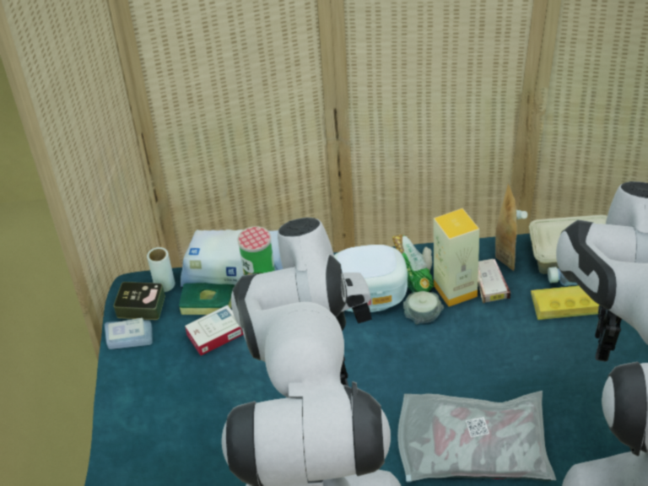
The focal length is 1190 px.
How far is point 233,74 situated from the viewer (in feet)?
9.445

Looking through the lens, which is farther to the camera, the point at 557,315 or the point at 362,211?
the point at 362,211

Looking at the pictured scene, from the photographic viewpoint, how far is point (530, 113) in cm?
300.7

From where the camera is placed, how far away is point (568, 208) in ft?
10.549

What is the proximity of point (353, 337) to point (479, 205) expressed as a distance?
86.2 cm

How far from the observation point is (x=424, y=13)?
2823 millimetres

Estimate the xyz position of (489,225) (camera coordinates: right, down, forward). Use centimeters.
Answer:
(45.9, -4.8, 330.5)

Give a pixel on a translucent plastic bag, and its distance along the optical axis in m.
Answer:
(506, 454), 2.242 m

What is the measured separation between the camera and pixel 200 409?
2.425 metres

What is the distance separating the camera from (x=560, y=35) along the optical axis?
9.290ft

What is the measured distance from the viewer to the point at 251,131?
3012 mm

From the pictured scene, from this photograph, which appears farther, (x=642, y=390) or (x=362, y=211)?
(x=362, y=211)

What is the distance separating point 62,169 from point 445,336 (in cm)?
87.3

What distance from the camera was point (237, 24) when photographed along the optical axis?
9.139 ft

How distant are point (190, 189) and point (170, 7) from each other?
0.547m

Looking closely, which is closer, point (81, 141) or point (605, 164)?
point (81, 141)

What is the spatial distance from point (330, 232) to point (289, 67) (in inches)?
23.28

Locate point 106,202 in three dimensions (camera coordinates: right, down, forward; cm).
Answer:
(-49.8, -9.2, 273.6)

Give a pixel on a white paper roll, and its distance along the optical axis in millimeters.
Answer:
(163, 264), 2606 millimeters

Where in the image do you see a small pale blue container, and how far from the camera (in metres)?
[127, 337], 2.546 metres
